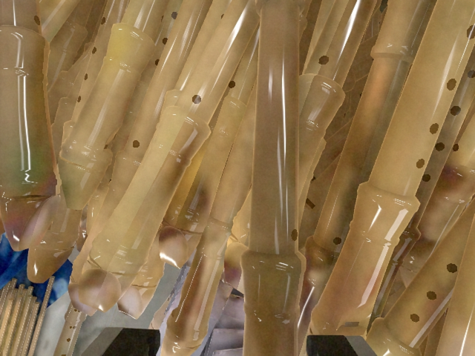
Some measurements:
* **the recorder @ (271, 267) depth value:** 11.9 centimeters
* **the spot at (241, 26) distance (gripper tips):** 16.4 centimeters
* **distance from camera to the spot at (11, 181):** 15.8 centimeters
* **left-right and up-down from the gripper's centerline to the recorder @ (271, 267):** 1.5 centimeters to the right / 1.4 centimeters up
* **pre-approach end effector alignment for the spot at (11, 181):** 12.3 centimeters to the left / 4.9 centimeters up
* **the spot at (103, 282) depth from viewpoint:** 16.5 centimeters
* **required lateral move for the spot at (103, 282):** left
